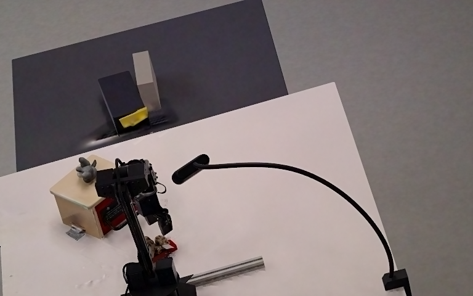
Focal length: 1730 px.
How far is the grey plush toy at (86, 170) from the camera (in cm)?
432.5
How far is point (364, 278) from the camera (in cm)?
377.9
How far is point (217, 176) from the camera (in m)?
4.191
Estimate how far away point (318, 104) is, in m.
4.342
